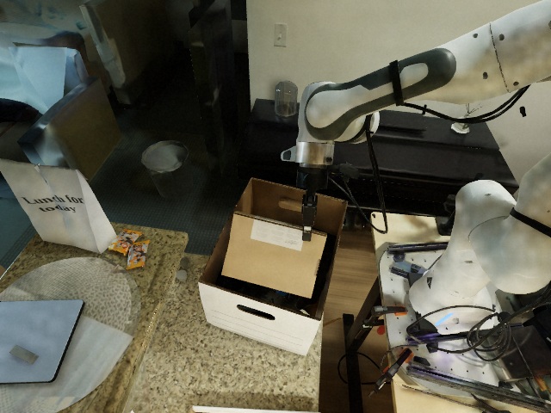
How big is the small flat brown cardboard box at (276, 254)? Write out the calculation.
Real size ≈ 22.8 cm
Edges: (228, 243), (319, 265)
Size in the image = √((319 - 228)² + (265 - 243)²) = 94 px
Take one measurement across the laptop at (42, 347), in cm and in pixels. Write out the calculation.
Real size ≈ 21.6 cm
Edges: (42, 300), (42, 382)
Size in the image = 382 - 300 = 82 px
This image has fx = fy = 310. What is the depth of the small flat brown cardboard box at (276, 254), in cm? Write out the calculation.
Distance from the camera = focal length × real size / size in the image = 310 × 22.8 / 94 = 75.2 cm
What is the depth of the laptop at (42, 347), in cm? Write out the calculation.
Distance from the camera = focal length × real size / size in the image = 310 × 21.6 / 82 = 81.7 cm
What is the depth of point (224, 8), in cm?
210.5
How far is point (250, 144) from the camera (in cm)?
168.1
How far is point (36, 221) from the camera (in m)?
0.944
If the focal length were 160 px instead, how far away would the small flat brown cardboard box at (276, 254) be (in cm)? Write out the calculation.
Distance from the camera = focal length × real size / size in the image = 160 × 22.8 / 94 = 38.8 cm
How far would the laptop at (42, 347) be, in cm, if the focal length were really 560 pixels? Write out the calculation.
Distance from the camera = focal length × real size / size in the image = 560 × 21.6 / 82 = 147.5 cm
